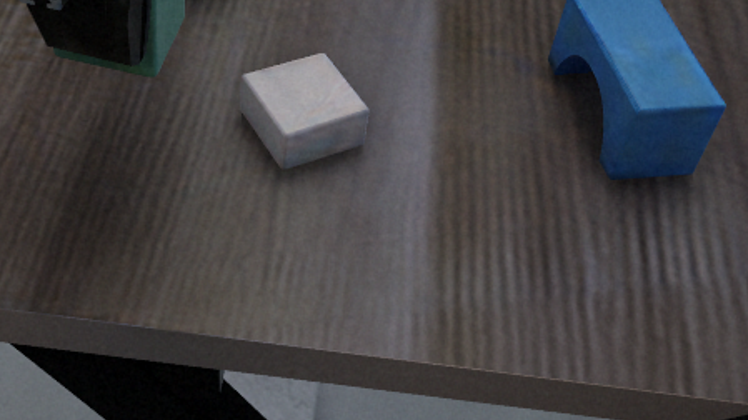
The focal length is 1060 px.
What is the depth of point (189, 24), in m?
0.362
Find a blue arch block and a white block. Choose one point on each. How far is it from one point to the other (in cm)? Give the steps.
Blue arch block: pixel (638, 135), depth ≈ 31.8 cm
White block: pixel (290, 115), depth ≈ 31.5 cm
Offset across the image ≈ 10.5 cm
Depth offset = 31.8 − 31.5 = 0.3 cm
Distance = √(offset across the image² + depth offset²) = √(10.5² + 0.3²) = 10.5 cm
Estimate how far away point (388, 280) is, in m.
0.299
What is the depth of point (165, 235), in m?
0.301
